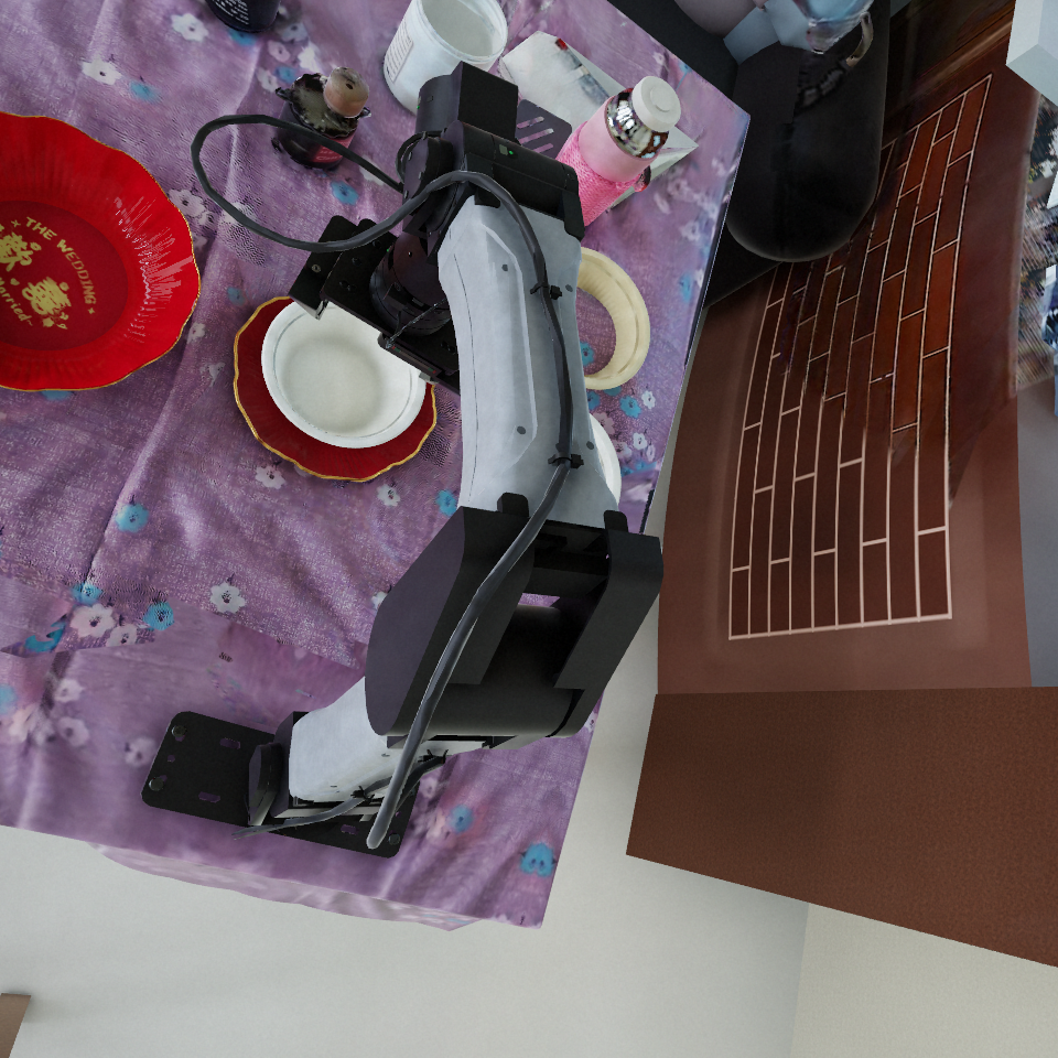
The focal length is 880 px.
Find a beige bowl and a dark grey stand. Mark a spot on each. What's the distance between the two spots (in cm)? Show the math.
Beige bowl: at (615, 285), depth ≈ 93.8 cm
Dark grey stand: at (560, 128), depth ≈ 82.7 cm
Offset across the image ≈ 12.8 cm
Depth offset = 93.8 − 82.7 = 11.1 cm
Distance = √(offset across the image² + depth offset²) = √(12.8² + 11.1²) = 16.9 cm
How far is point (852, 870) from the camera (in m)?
1.26
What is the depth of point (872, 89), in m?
1.58
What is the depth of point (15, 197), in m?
0.67
